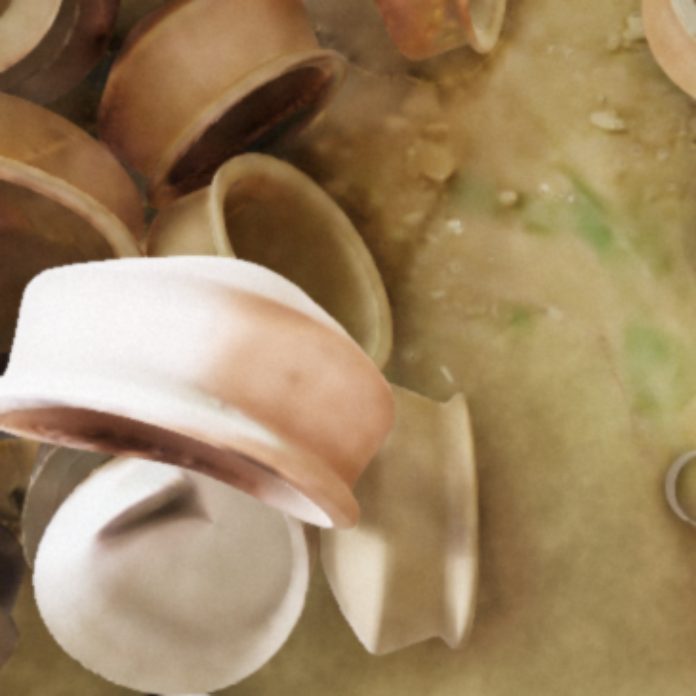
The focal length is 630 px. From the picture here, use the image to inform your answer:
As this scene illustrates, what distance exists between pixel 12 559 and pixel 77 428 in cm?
14.8

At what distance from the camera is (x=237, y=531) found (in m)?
0.347

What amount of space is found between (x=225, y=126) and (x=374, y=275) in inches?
5.18

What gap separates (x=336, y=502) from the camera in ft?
0.673

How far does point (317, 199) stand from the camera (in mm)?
368

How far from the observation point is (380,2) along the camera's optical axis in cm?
33.1

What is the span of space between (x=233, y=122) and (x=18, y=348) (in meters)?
0.235

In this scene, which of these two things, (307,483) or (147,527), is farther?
(147,527)

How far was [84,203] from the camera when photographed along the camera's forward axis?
0.872 feet

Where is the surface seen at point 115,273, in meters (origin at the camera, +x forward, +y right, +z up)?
(0.196, -0.066, 0.022)

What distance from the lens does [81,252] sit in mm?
353

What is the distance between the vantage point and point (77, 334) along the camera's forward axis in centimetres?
19.3

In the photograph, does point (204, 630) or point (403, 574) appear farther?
point (204, 630)

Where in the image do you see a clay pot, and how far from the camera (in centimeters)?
(279, 384), 18.6 centimeters

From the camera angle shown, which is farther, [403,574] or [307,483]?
[403,574]

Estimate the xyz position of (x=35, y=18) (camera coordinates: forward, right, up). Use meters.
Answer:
(0.270, -0.120, 0.130)

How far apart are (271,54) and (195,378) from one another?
0.622 ft

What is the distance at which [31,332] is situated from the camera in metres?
0.213
